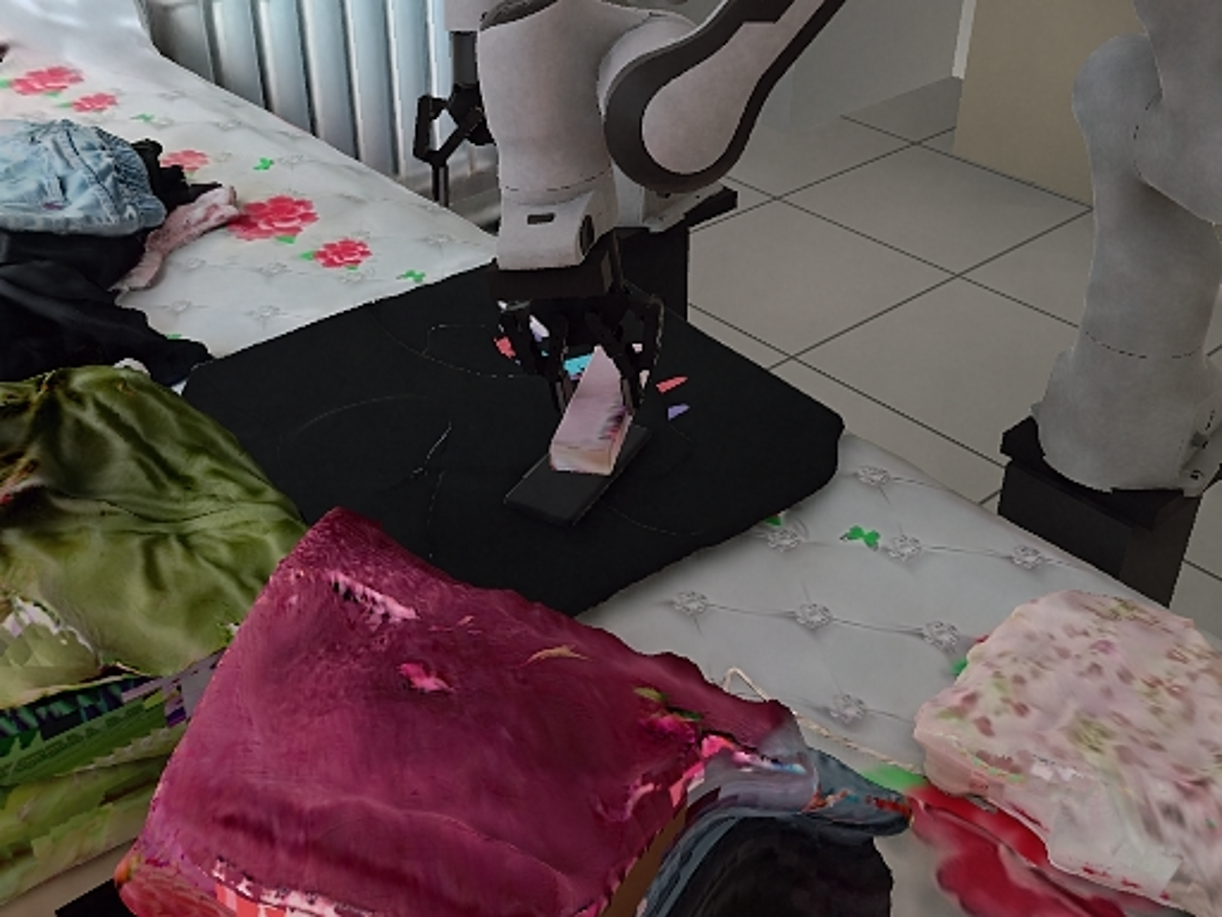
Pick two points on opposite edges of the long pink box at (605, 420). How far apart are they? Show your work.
Actual span ≈ 5.5 cm
Edges: (568, 403), (627, 430)
Span in pixels = √((627 − 568)² + (430 − 403)²) = 65 px
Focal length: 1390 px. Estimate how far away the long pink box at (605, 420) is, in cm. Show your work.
Depth = focal length × actual span / span in pixels = 1390 × 5.5 / 65 = 117.6 cm
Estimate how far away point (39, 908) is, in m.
0.86
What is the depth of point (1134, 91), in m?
1.15
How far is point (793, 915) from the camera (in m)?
0.85
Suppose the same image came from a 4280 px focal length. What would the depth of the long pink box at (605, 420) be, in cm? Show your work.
Depth = focal length × actual span / span in pixels = 4280 × 5.5 / 65 = 362.2 cm
